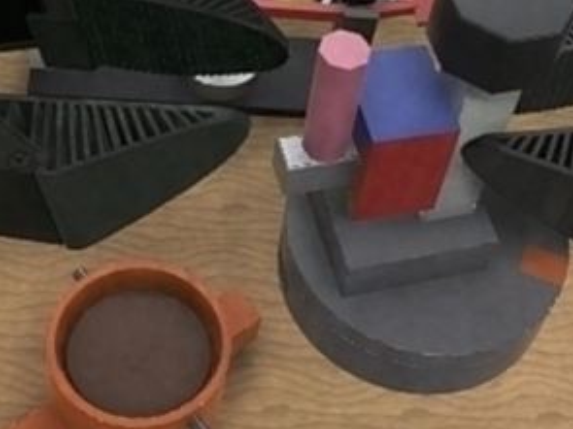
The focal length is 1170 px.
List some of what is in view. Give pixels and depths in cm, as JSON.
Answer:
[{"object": "block", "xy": [387, 119], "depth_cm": 29.7}]

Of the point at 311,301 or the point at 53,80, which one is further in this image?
the point at 53,80

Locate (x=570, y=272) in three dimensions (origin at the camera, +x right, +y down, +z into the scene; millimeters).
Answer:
(143, 29, 593)

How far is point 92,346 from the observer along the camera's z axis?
0.484 meters

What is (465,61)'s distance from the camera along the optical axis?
277 millimetres

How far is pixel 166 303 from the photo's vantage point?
49.9 centimetres

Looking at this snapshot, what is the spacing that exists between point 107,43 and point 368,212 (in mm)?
87

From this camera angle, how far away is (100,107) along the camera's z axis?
11.18 inches

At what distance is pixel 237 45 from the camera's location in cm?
30.8

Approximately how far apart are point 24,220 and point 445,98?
0.111 meters

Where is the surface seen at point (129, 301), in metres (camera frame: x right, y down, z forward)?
(-0.066, 0.036, 0.497)

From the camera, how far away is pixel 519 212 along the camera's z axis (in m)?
0.365

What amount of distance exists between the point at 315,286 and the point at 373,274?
19 mm

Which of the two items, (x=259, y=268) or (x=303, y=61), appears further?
(x=303, y=61)

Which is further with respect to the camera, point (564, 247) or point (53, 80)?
point (53, 80)

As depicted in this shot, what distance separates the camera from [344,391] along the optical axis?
541 millimetres

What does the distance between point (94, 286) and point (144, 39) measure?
19.2 cm

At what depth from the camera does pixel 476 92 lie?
292 millimetres
